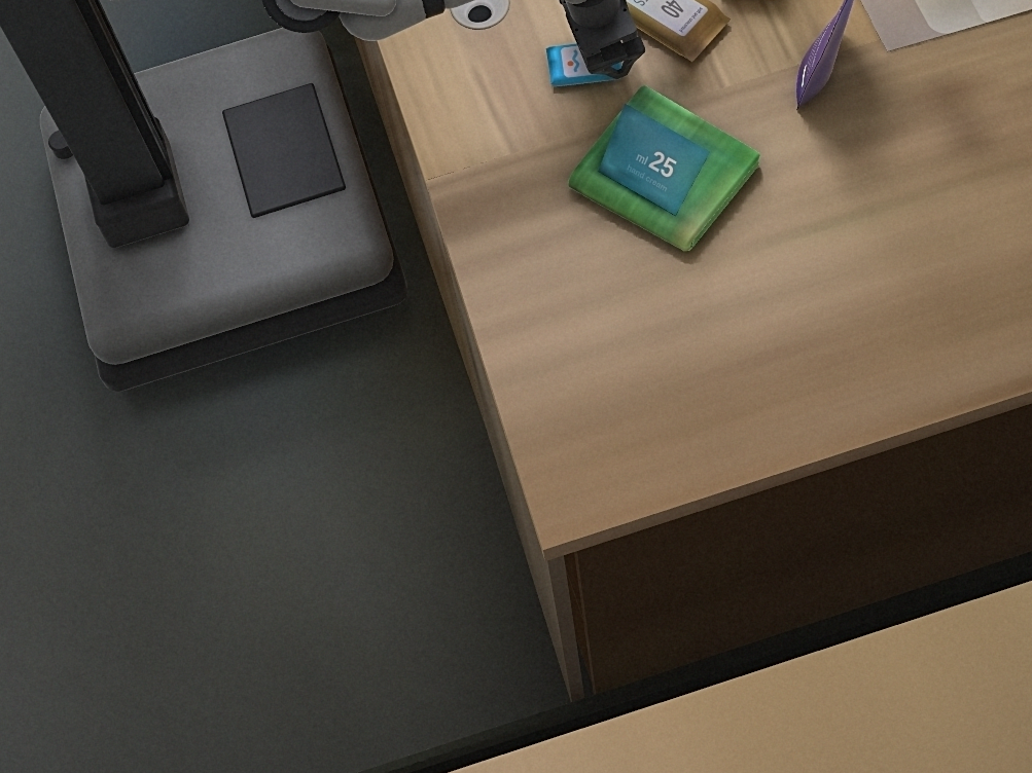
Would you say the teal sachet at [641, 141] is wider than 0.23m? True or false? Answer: False
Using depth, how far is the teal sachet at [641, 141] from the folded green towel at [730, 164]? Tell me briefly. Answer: Straight line: 0.10m.
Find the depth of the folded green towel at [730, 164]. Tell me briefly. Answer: The camera is 2.05m from the folded green towel at [730, 164].
